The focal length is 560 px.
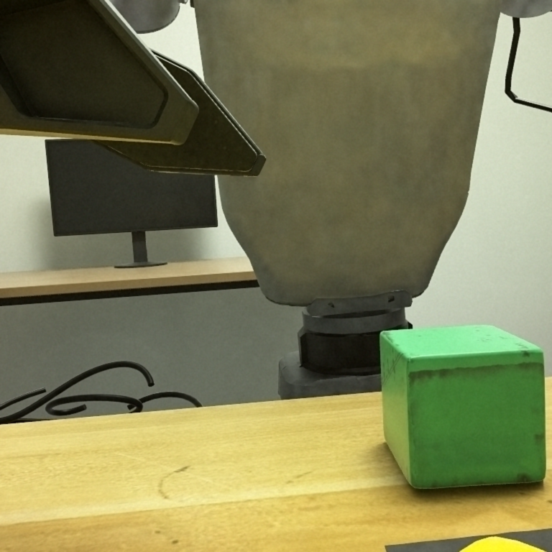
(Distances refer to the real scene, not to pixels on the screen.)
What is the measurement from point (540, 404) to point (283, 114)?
260mm

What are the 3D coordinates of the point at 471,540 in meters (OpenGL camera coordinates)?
(0.048, -0.065, -0.139)

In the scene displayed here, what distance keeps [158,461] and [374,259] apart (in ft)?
0.846

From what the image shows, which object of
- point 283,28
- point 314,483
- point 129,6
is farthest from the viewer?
point 129,6

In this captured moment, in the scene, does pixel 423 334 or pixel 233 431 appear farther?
pixel 233 431

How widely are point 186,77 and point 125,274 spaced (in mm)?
1662

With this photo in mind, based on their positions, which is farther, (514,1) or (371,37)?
(514,1)

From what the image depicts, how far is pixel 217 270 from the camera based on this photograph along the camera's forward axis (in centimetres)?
170.7

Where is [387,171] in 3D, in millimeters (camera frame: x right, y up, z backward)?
(76, 72, -387)

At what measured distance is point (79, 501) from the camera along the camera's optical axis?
0.563 ft

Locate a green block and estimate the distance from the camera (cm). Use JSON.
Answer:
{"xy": [489, 434], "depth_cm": 16.3}

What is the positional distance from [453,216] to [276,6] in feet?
0.634

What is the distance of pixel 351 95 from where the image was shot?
361mm

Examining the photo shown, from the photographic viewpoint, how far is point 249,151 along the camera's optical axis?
147 millimetres

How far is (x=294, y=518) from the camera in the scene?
154 millimetres

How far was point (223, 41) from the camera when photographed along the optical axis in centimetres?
35.9

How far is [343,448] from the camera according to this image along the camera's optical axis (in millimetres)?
200

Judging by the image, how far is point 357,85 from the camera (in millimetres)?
358
